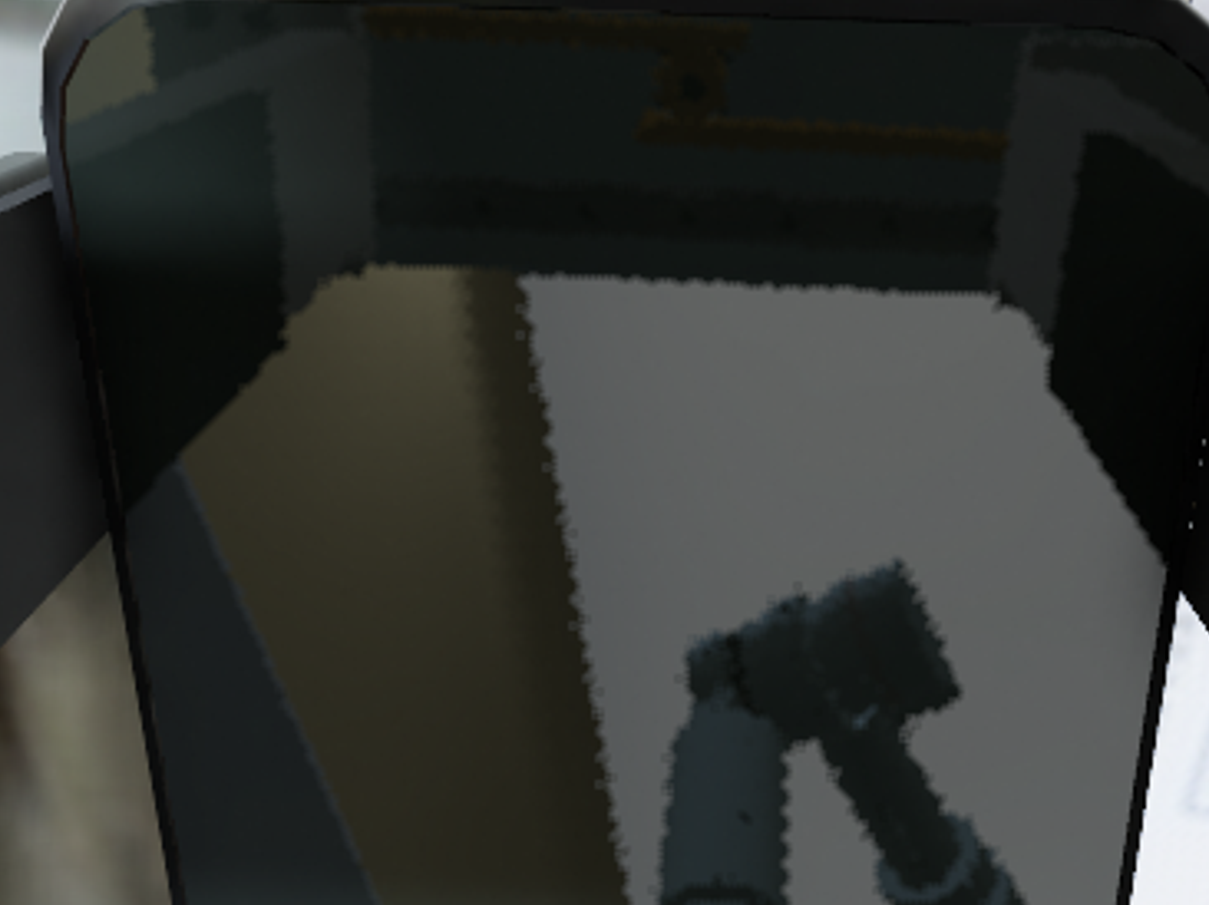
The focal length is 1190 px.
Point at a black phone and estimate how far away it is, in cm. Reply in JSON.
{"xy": [880, 417], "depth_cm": 8.8}
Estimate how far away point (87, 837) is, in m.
0.125
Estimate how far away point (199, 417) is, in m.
0.089
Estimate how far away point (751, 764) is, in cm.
9.9
